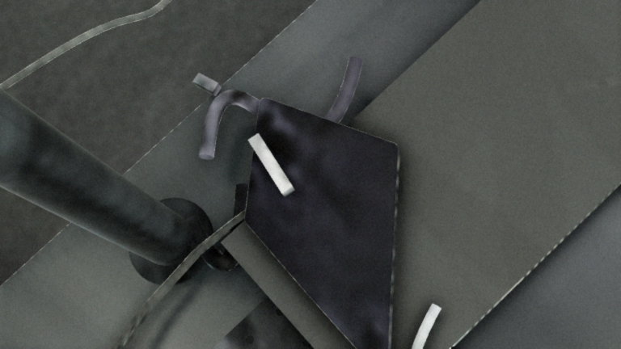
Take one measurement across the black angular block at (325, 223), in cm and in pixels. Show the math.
True size ≈ 9.3 cm
Edges: (244, 220), (396, 227)
Size in pixels = √((396 − 244)² + (227 − 220)²) = 152 px
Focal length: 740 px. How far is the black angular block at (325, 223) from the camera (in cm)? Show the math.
Distance from the camera = focal length × true size / size in pixels = 740 × 9.3 / 152 = 45.3 cm
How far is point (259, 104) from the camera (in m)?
0.477
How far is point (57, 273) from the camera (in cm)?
50.5
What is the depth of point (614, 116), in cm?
44.9
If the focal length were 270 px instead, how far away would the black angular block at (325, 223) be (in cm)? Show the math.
Distance from the camera = focal length × true size / size in pixels = 270 × 9.3 / 152 = 16.5 cm
